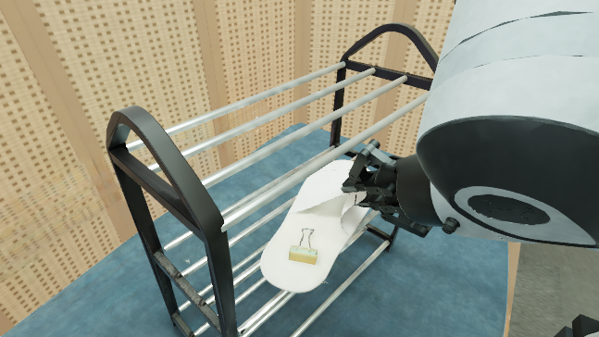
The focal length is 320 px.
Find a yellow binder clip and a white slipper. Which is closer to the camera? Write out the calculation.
Yellow binder clip: at (295, 255), depth ≈ 37.9 cm
White slipper: at (316, 202), depth ≈ 44.7 cm
Comparison: 37.9 < 44.7
Answer: yellow binder clip
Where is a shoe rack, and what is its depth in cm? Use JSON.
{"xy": [205, 212], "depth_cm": 23.5}
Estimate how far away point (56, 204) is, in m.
0.856
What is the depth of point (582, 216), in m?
0.127
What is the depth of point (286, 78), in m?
1.244
